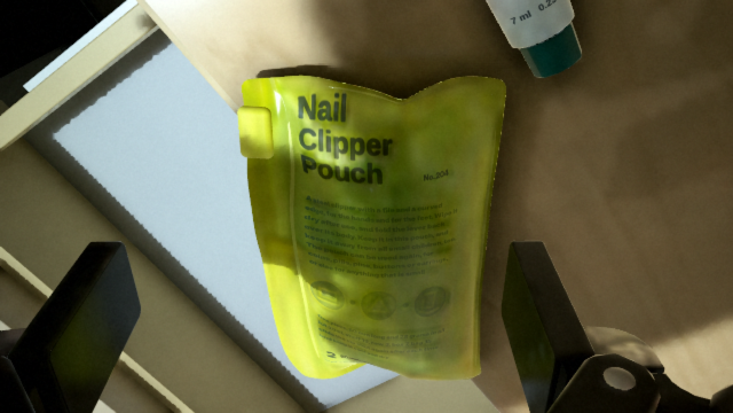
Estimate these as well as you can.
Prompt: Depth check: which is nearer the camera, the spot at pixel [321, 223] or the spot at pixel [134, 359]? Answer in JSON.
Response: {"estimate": "spot at pixel [321, 223]"}

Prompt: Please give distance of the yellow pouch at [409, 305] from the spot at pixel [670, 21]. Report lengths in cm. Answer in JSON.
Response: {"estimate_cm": 8.9}

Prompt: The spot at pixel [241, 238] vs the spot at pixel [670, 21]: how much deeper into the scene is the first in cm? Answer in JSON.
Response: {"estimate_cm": 28.3}

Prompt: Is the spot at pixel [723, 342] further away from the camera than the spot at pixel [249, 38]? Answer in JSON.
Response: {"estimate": true}

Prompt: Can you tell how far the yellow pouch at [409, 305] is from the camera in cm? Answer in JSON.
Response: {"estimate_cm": 14.6}

